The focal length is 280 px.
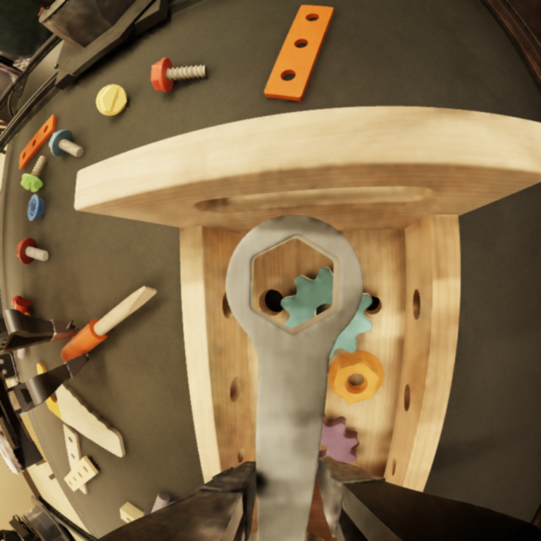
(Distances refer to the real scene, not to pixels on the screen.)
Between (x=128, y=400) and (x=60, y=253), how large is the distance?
179mm

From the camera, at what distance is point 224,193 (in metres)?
0.066

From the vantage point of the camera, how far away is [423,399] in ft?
0.318

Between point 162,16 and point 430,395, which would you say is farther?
point 162,16

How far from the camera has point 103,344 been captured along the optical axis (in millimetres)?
233

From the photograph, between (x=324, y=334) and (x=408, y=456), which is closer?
(x=324, y=334)

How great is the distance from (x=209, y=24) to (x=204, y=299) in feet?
0.893

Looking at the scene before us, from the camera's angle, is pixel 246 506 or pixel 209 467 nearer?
pixel 246 506

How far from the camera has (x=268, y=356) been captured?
0.073 metres

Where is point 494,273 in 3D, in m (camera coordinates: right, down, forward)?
(0.149, 0.002, 0.142)

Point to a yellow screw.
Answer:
(115, 101)

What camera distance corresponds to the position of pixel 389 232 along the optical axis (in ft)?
0.489

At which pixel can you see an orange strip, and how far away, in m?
(311, 34), 0.165 m

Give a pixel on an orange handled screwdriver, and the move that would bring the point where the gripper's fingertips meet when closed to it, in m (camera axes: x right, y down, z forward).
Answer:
(90, 332), offset (-0.158, -0.017, 0.114)

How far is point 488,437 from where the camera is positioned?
0.140 m

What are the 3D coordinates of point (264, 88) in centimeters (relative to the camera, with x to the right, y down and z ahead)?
(-0.5, -14.1, 18.3)

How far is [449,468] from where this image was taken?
0.148m

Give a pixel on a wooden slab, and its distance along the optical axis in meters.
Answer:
(77, 480), 0.262 meters

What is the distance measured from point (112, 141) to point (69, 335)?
7.62 inches

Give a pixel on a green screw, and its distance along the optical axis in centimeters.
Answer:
(32, 182), 24.5 centimeters

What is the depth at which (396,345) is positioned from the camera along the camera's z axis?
0.489 feet

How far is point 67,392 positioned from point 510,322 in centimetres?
44.1

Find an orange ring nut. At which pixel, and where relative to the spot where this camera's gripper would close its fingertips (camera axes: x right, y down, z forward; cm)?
(343, 370), offset (3.5, -1.3, 6.4)
